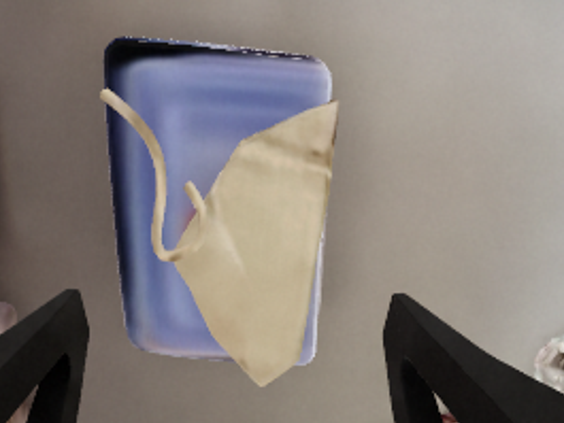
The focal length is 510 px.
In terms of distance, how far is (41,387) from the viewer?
0.305 ft

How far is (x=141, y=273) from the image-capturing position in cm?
15.8

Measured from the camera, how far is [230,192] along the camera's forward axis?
145 millimetres

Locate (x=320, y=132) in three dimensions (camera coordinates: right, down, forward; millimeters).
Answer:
(11, -22, 143)

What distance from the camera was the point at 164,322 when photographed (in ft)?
0.541

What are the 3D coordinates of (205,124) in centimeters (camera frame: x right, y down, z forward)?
(-2.2, -2.5, 14.4)

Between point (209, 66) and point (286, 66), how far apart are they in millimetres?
22

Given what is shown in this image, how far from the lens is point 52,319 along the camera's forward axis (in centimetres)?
8.7

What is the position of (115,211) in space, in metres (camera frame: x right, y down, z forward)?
(-0.051, 0.000, 0.150)

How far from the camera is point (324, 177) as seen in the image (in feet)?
0.479

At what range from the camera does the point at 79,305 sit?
105 mm

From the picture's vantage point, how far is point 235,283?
0.151m

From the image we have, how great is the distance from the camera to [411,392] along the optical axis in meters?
0.100
